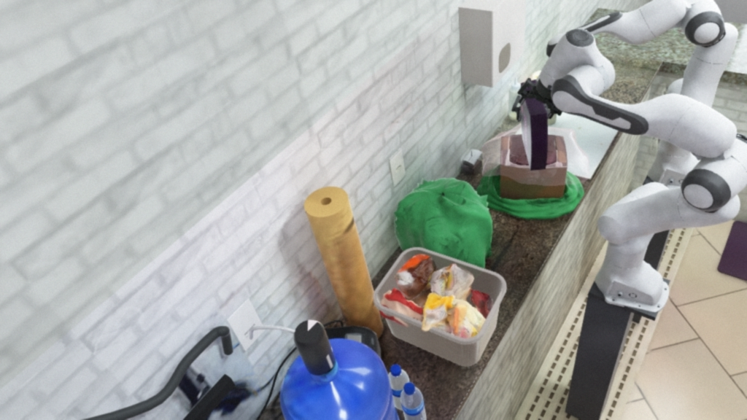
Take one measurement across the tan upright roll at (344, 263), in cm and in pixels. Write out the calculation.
True span ≈ 11.8 cm
Opposite edges: (326, 269), (364, 258)
Apparent span = √((364 − 326)² + (269 − 258)²) = 40 px
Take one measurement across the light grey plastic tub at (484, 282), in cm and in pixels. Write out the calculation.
True span ≈ 38.7 cm
Opposite edges: (383, 277), (496, 326)
Apparent span = √((496 − 383)² + (326 − 277)²) = 123 px
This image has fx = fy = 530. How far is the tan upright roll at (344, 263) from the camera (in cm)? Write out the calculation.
Depth = focal length × true span ÷ apparent span = 530 × 11.8 ÷ 40 = 156.3 cm
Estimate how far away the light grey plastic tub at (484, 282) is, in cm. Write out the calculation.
Depth = focal length × true span ÷ apparent span = 530 × 38.7 ÷ 123 = 166.8 cm
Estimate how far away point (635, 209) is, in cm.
146.9
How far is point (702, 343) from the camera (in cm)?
256.0
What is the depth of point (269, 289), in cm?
149.3
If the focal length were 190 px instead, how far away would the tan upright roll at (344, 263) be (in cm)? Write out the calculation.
Depth = focal length × true span ÷ apparent span = 190 × 11.8 ÷ 40 = 56.0 cm
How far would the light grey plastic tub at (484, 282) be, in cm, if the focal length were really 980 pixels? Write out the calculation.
Depth = focal length × true span ÷ apparent span = 980 × 38.7 ÷ 123 = 308.3 cm
